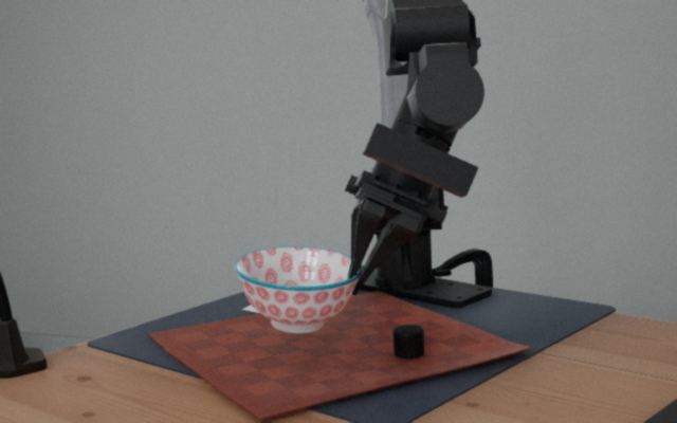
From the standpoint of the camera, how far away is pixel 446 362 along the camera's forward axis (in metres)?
0.950

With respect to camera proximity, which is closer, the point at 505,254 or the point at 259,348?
the point at 259,348

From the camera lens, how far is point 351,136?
2.864 metres

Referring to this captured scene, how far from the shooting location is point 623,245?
8.714 feet

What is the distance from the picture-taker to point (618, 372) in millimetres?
919

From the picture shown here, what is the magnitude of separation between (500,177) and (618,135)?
0.317m

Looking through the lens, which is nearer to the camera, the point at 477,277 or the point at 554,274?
the point at 477,277

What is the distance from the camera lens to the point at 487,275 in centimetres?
123.2

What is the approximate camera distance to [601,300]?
106.44 inches

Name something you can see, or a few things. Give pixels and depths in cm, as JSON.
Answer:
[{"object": "white bowl", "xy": [289, 275], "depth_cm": 102.8}, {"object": "reddish-brown checkerboard", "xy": [353, 339], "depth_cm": 102.8}, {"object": "black cylinder", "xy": [406, 334], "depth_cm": 95.9}]

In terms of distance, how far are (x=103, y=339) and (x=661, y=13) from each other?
187.2 centimetres

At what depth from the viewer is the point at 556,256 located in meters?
2.723

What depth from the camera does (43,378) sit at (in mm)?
969

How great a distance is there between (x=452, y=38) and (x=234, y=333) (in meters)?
0.372

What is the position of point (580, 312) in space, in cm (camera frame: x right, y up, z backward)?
(25.3, -10.6, -109.4)

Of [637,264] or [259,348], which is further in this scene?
[637,264]

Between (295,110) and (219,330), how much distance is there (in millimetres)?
1876

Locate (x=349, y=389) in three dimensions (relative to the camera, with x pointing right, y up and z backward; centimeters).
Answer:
(0.9, -15.2, -88.9)
